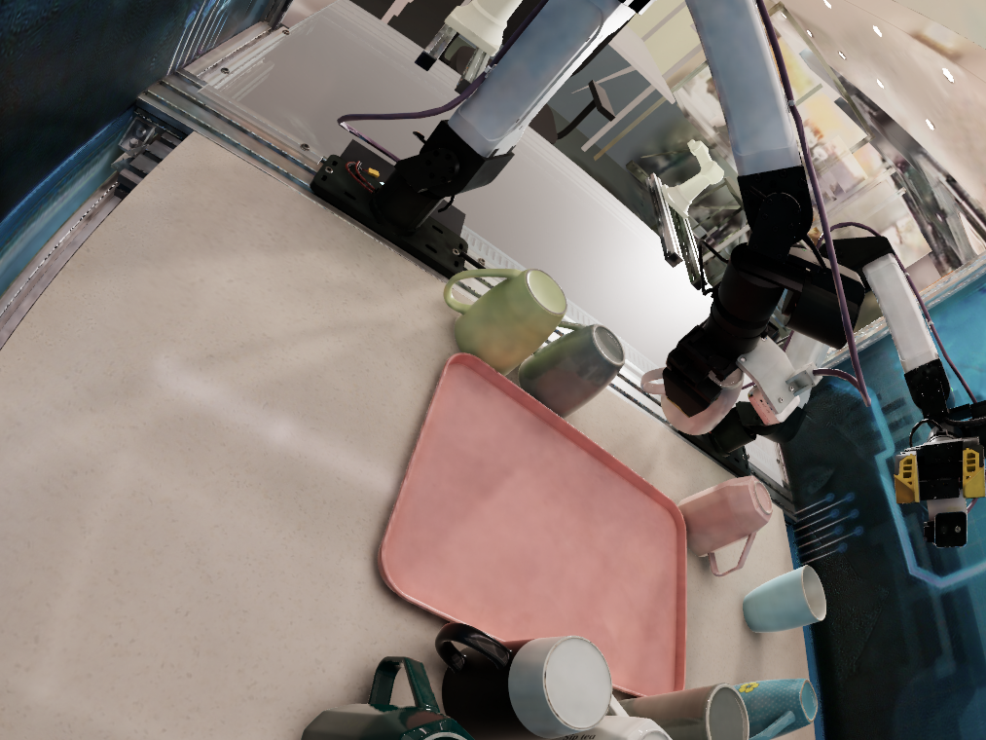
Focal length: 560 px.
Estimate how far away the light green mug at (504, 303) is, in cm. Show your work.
Physical size ≈ 11.6 cm
Opposite edges: (457, 346), (541, 270)
Size in the image = √((541 - 457)² + (346 - 270)²) = 113 px
Distance from the camera = focal length · physical size / size in the image = 560 · 11.6 / 113 = 57.5 cm
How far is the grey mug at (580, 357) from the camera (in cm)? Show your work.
Physical size ≈ 10.9 cm
Opposite edges: (539, 402), (608, 328)
Size in the image = √((608 - 539)² + (402 - 328)²) = 101 px
Distance from the camera = focal length · physical size / size in the image = 560 · 10.9 / 101 = 60.4 cm
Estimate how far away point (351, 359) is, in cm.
48.2
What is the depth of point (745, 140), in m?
0.393
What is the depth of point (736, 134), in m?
0.395
